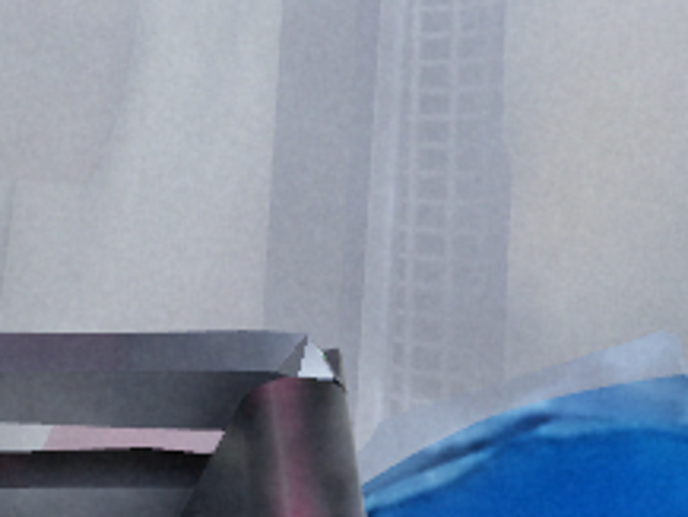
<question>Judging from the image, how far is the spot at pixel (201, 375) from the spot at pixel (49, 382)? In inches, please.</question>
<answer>Around 0.5 inches.</answer>
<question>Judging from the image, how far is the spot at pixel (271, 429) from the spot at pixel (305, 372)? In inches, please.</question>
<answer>Around 0.3 inches.</answer>
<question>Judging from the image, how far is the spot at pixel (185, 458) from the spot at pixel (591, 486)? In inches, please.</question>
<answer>Around 6.0 inches.</answer>
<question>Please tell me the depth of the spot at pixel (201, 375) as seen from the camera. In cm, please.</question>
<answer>Roughly 20.8 centimetres from the viewpoint.</answer>
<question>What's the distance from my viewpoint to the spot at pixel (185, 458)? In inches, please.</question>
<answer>I'd say 8.8 inches.</answer>
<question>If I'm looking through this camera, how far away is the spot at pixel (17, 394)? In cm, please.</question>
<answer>20.7 centimetres.</answer>
